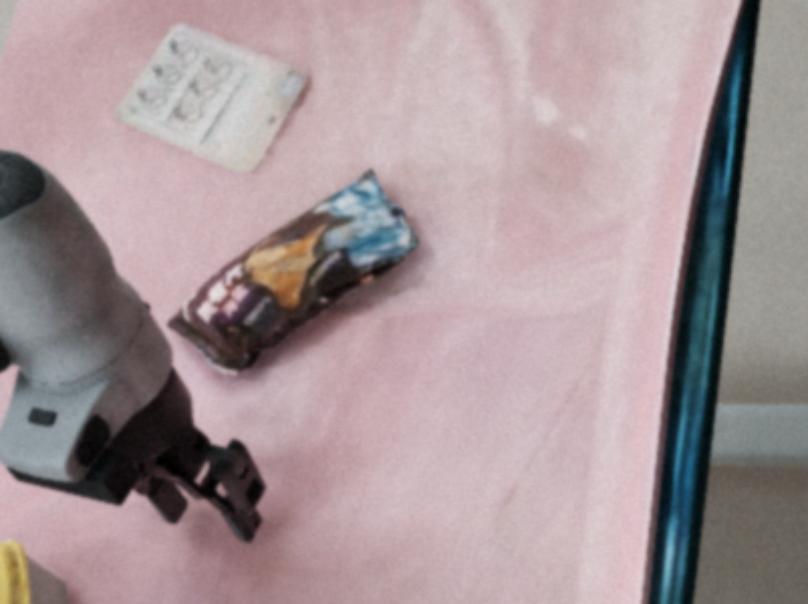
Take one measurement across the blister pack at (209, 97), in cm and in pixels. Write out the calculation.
Real size ≈ 10.5 cm
Endpoints: (187, 150), (234, 42)
Apparent size = √((234 - 187)² + (150 - 42)²) = 118 px
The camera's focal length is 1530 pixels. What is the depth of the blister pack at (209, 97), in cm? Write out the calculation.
Depth = focal length × real size / apparent size = 1530 × 10.5 / 118 = 136.1 cm
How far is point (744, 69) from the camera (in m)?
1.11
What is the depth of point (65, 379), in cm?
94.5
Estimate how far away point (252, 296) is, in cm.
115.8
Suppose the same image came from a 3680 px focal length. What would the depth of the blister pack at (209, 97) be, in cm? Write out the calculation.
Depth = focal length × real size / apparent size = 3680 × 10.5 / 118 = 327.5 cm
